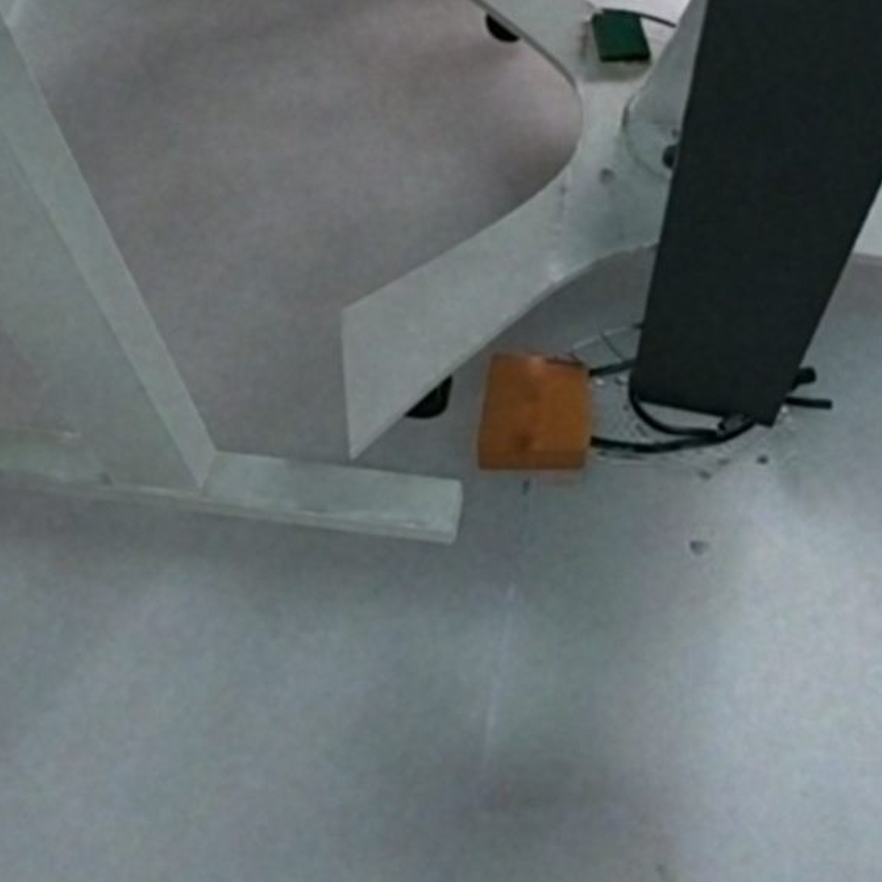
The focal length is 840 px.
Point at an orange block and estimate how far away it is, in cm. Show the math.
Position in the image: (536, 395)
Edge pixels: (532, 356), (532, 470)
Apparent size = 470 − 356 = 114 px
Actual size ≈ 11.1 cm
Distance = focal length × actual size ÷ apparent size = 840 × 11.1 ÷ 114 = 81.8 cm
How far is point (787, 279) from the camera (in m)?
0.659
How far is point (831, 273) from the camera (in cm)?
64.5
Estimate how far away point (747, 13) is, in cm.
50.6
